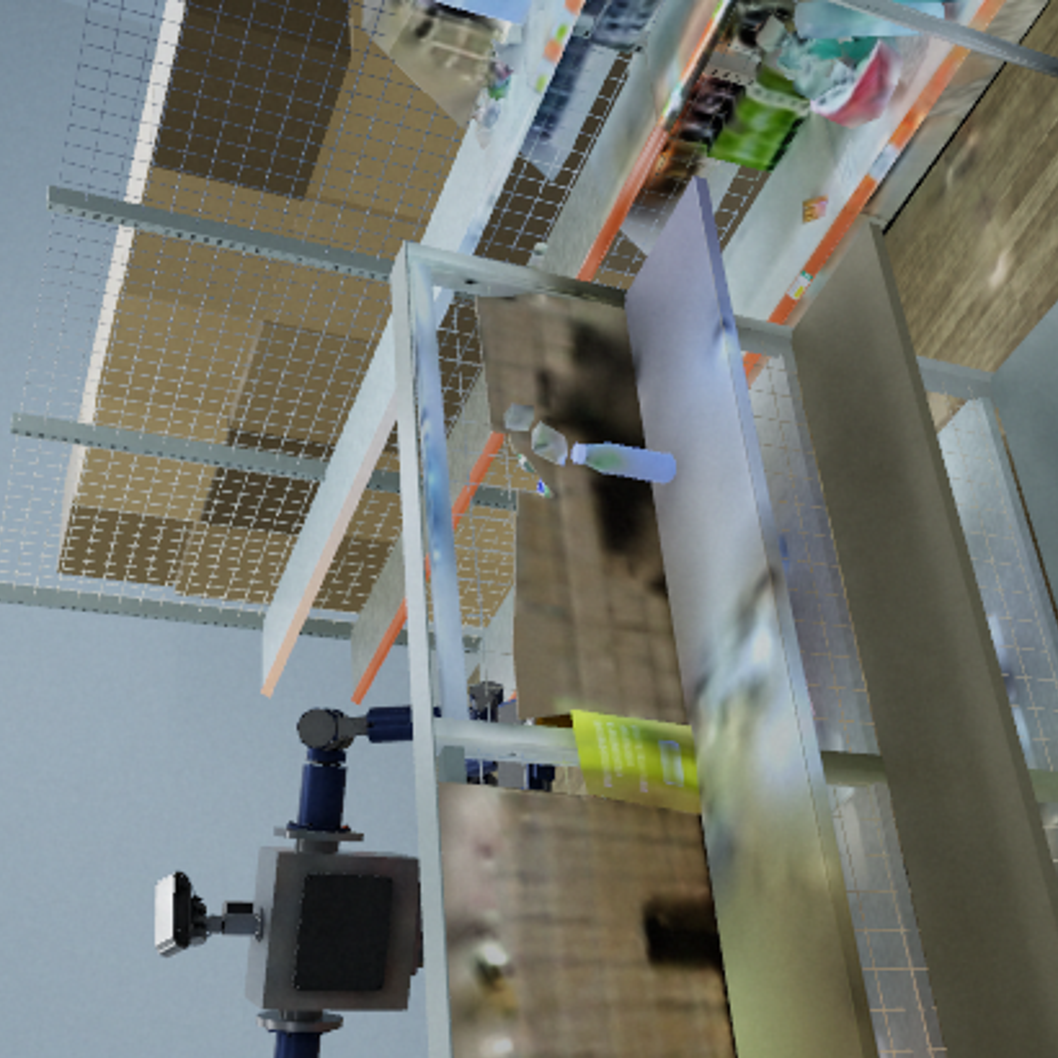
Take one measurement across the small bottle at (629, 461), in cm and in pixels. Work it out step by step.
Real span ~ 14.8 cm
Edge pixels: (586, 454), (675, 470)
Apparent span = sqrt((675 - 586)**2 + (470 - 454)**2) = 90 px
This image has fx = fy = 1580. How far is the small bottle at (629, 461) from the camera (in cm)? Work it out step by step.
Depth = focal length * real span / apparent span = 1580 * 14.8 / 90 = 259.8 cm
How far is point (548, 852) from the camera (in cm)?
215.3
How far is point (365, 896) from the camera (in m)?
2.904
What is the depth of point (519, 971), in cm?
203.7
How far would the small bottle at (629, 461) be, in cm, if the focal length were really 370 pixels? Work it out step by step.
Depth = focal length * real span / apparent span = 370 * 14.8 / 90 = 60.8 cm
